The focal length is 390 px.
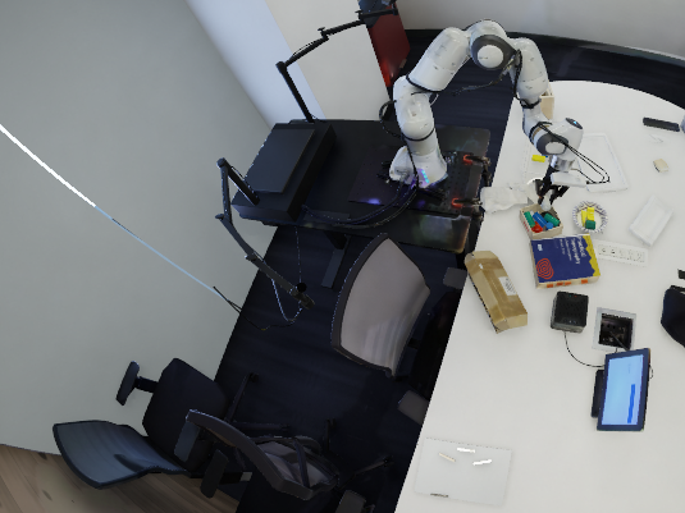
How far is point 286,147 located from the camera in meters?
1.688

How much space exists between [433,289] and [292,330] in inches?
35.89

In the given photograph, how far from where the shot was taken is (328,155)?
173.1 centimetres

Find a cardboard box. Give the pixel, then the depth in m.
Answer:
[501,292], 1.242 m

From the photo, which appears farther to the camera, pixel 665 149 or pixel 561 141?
pixel 665 149

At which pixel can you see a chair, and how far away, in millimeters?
[389, 301], 1428 millimeters

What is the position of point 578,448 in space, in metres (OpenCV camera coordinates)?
(0.747, 0.625, 0.993)

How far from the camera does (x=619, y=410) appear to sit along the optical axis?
0.906 meters

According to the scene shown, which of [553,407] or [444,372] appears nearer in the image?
[553,407]

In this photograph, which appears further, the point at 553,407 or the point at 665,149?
the point at 665,149

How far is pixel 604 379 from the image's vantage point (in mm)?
1010

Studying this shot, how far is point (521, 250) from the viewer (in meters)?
1.379

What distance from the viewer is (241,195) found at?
66.03 inches

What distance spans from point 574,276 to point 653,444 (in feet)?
2.206

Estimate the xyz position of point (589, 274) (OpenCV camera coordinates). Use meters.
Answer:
(0.874, 0.059, 1.195)

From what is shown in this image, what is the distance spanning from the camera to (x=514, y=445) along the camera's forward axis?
1.079 m

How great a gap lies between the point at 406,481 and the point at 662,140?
1.867 m

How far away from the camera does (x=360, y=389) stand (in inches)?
82.91

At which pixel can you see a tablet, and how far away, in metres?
(610,407), 0.943 metres

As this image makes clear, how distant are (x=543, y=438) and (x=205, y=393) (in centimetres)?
150.1
